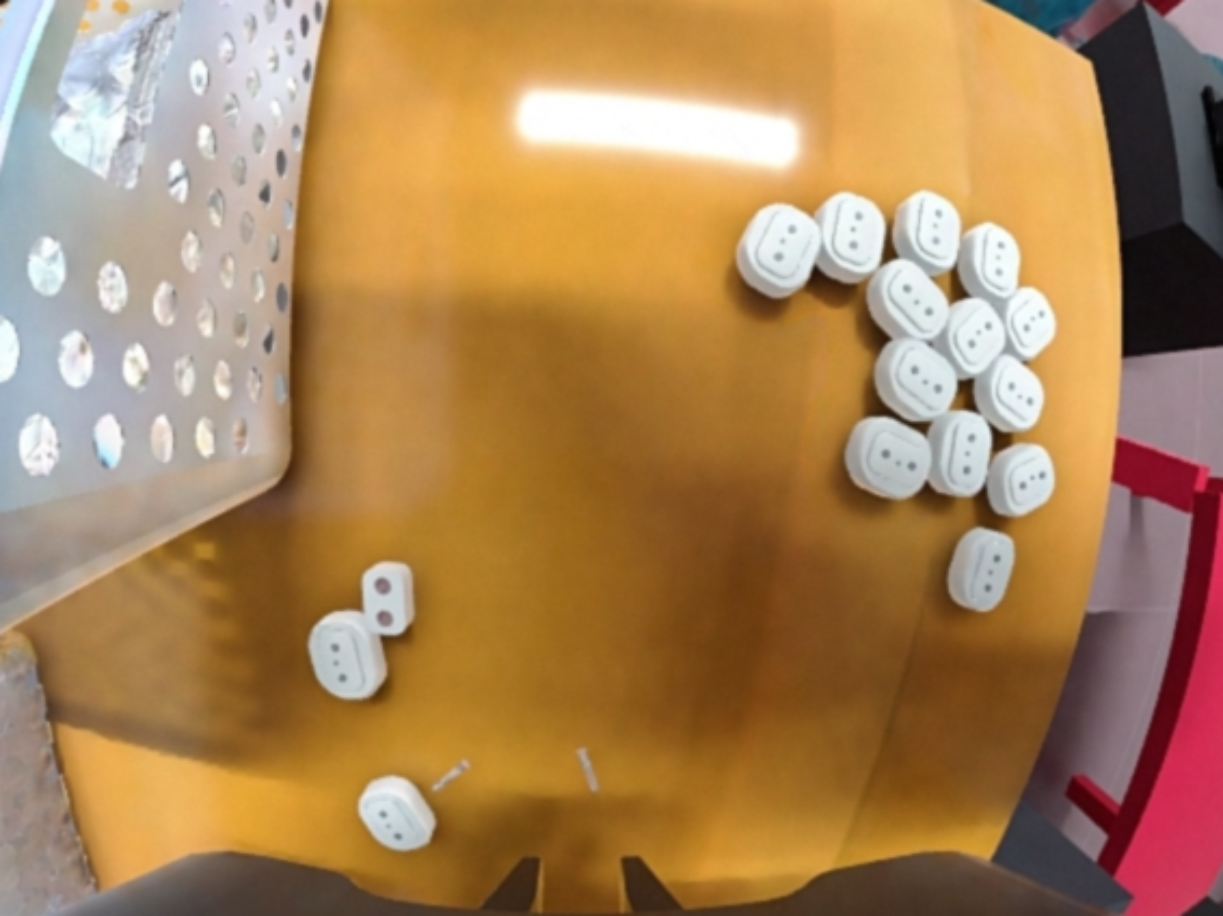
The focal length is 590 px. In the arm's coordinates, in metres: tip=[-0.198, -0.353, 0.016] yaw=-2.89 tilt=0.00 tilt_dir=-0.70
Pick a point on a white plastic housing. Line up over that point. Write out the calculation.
White plastic housing: pixel (338, 655)
Spot straight below the gripper: (581, 773)
Gap right in the image ≈ -0.061 m
Gap up in the image ≈ 0.038 m
Image right, in the arm's axes = (cos(yaw), sin(yaw)) = (cos(-2.89), sin(-2.89)) = (-0.969, -0.249)
Image up, in the arm's axes = (-sin(yaw), cos(yaw)) = (0.249, -0.969)
Move = gap right × image right + gap up × image up = -0.061 × (-0.969, -0.249) + 0.038 × (0.249, -0.969) = (0.069, -0.022) m
Target = tip + move = (-0.198, -0.353) + (0.069, -0.022) = (-0.129, -0.375) m
Distance to move = √(0.069² + (-0.022)²) = 0.072 m
Lined up before the move (within 0.02 m)? 0.072 ≥ 0.02, so no
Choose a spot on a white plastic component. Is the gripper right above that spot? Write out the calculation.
White plastic component: pixel (861, 251)
Spot straight below the gripper: (581, 773)
Gap right in the image ≈ 0.069 m
Gap up in the image ≈ 0.139 m
Image right, in the arm's axes = (cos(yaw), sin(yaw)) = (cos(-2.89), sin(-2.89)) = (-0.969, -0.249)
Image up, in the arm's axes = (-sin(yaw), cos(yaw)) = (0.249, -0.969)
Move = gap right × image right + gap up × image up = 0.069 × (-0.969, -0.249) + 0.139 × (0.249, -0.969) = (-0.032, -0.152) m
Target = tip + move = (-0.198, -0.353) + (-0.032, -0.152) = (-0.230, -0.505) m
Distance to move = √((-0.032)² + (-0.152)²) = 0.155 m
Lined up (within 0.02 m)? 0.155 ≥ 0.02, so no
